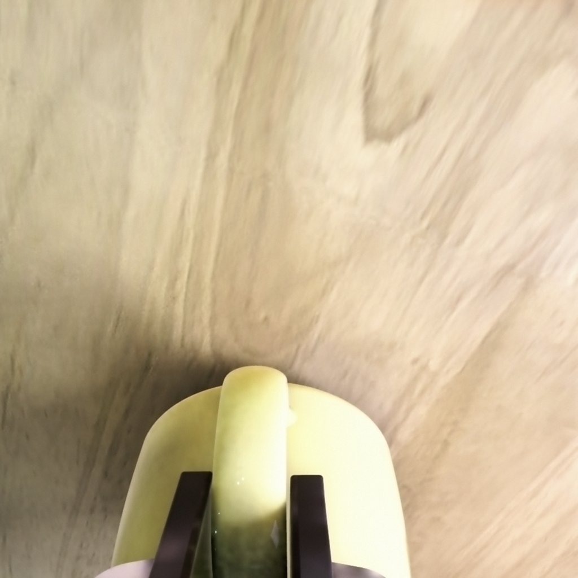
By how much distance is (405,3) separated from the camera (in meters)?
0.142

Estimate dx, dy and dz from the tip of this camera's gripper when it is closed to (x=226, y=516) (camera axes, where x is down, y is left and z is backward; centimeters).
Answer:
(-0.5, 0.4, 1.5)

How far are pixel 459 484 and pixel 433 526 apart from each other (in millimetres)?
29

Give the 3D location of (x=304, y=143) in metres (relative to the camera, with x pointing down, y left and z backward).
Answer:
(-0.038, -0.004, -0.164)

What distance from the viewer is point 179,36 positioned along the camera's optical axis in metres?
0.151

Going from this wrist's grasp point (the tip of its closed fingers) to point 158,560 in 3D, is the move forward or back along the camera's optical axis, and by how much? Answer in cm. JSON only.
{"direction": "back", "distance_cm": 3.0}

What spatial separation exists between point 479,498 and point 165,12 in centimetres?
20.4

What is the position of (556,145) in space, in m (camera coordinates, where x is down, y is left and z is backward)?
(-0.036, -0.068, -0.158)

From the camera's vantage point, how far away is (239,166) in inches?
6.67

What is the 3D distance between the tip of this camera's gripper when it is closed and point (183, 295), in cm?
8.1

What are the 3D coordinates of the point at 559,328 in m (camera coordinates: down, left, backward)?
(0.012, -0.083, -0.191)

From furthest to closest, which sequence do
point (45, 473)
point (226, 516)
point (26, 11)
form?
point (45, 473) → point (26, 11) → point (226, 516)

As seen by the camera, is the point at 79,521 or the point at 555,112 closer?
the point at 555,112

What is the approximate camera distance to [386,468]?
18.8 cm

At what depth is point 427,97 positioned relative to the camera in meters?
0.154

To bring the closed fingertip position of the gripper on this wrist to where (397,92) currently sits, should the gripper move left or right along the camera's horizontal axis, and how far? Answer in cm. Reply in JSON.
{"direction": "right", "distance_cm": 3.5}

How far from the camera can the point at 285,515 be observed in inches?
4.89

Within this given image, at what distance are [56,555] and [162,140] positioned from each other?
0.225 meters

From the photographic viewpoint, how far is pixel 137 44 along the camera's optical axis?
15.3 centimetres

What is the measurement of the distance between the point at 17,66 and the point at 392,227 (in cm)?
10.7

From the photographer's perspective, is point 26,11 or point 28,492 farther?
point 28,492

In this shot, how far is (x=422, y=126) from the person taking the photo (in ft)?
0.519

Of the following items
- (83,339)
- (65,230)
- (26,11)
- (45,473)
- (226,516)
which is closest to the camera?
(226,516)

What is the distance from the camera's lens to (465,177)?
16.5 cm

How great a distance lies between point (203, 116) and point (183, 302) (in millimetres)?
63

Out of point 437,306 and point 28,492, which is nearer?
point 437,306

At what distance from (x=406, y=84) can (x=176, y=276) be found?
8.9 cm
